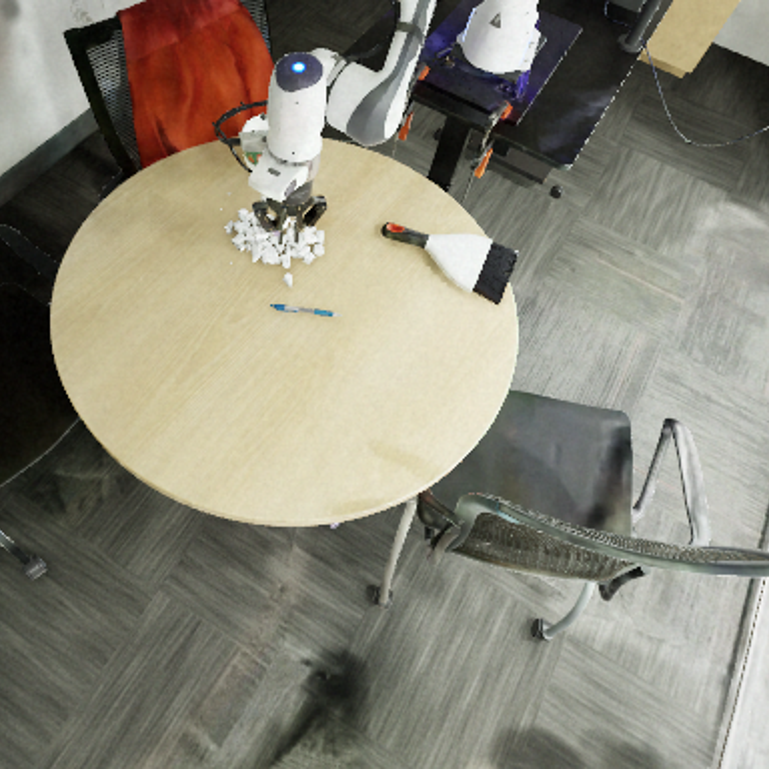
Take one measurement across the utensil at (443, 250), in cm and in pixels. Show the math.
Physical span ≈ 28.5 cm
Edges: (382, 224), (508, 278)
Span in the image = √((508 − 382)² + (278 − 224)²) = 137 px
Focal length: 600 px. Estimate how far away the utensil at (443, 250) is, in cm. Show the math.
Distance from the camera = focal length × physical span / span in the image = 600 × 28.5 / 137 = 124.8 cm
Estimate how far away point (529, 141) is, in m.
1.35
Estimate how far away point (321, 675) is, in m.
1.55
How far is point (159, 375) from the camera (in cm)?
109.5
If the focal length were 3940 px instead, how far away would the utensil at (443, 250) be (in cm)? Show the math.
Distance from the camera = focal length × physical span / span in the image = 3940 × 28.5 / 137 = 819.6 cm
